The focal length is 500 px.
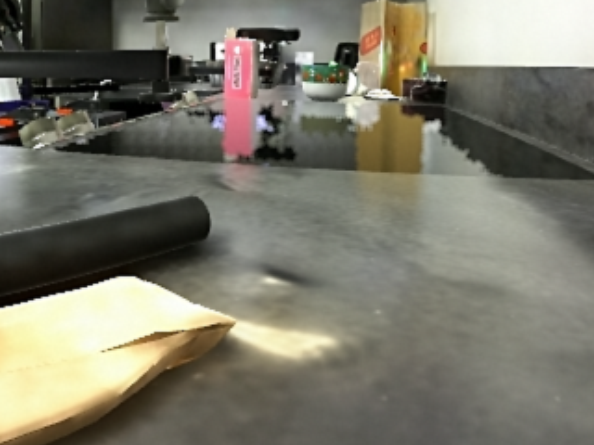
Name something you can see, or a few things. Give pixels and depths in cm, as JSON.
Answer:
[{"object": "pink sweetener box", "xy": [238, 69], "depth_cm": 117.4}]

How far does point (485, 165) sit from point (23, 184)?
0.380 meters

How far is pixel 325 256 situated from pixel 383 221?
63 millimetres

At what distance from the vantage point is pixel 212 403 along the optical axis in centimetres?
11.7

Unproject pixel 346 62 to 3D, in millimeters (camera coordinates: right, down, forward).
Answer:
(207, -610, 1900)

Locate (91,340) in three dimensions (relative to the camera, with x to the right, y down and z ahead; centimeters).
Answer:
(-4.8, 3.1, 11.5)

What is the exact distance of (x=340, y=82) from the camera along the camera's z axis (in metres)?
1.196

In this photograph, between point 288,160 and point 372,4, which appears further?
point 372,4

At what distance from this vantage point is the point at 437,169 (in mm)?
419

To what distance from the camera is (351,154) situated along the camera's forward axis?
18.67 inches

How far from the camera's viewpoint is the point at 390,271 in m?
0.203

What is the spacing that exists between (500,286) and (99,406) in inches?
5.94

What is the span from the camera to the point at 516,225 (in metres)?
0.264

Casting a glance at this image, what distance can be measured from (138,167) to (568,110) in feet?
1.660

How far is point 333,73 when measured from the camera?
1180 mm

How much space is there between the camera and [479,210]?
291 millimetres

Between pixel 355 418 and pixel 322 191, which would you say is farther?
pixel 322 191
